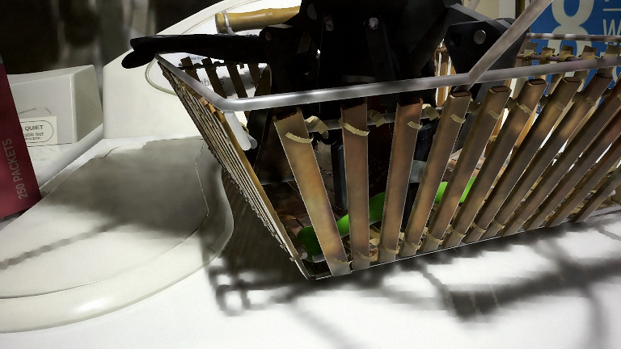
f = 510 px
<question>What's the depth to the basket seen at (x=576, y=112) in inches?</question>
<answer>about 8.2 inches</answer>
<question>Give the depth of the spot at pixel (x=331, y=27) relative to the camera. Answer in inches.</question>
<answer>about 9.4 inches</answer>
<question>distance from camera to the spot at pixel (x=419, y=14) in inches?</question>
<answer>about 8.4 inches</answer>
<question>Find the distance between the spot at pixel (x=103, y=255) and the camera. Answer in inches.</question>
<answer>about 10.0 inches</answer>
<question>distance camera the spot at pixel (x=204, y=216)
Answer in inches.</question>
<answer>about 11.8 inches</answer>
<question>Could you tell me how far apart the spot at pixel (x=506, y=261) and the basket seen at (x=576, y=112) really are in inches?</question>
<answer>about 3.1 inches</answer>
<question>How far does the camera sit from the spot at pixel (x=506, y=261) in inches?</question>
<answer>about 9.7 inches</answer>
